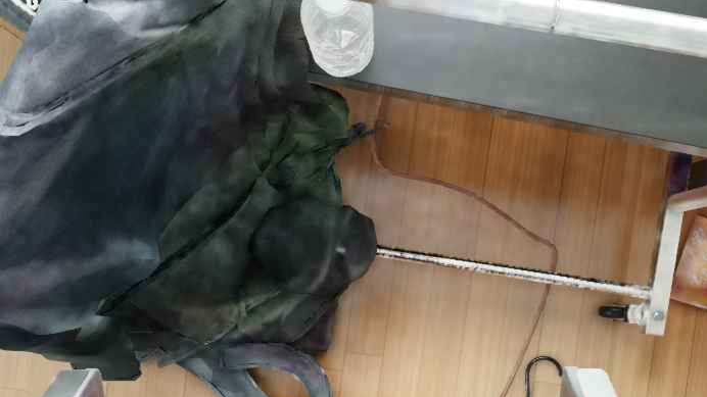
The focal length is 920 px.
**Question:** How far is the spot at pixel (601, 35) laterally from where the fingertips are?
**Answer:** Best guess: 125 millimetres right.

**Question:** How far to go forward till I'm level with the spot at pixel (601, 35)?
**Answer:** Estimated 354 millimetres.

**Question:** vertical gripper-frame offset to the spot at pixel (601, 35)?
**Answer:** About 17 millimetres up.

